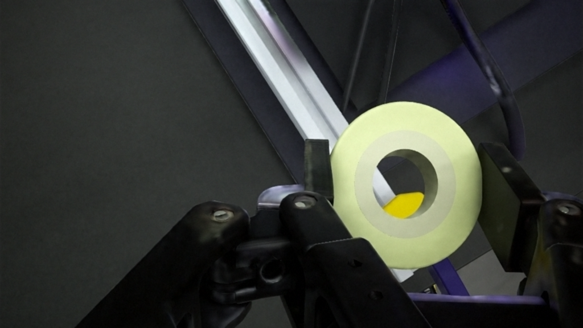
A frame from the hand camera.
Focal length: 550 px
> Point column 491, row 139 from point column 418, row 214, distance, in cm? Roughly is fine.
Close to 22 cm.
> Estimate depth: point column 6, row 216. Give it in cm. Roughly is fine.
It's about 36 cm away.
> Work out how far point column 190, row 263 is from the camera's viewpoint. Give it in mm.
Estimated at 103 mm.
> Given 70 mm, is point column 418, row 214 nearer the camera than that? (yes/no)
No.
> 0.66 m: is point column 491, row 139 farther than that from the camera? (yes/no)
No.
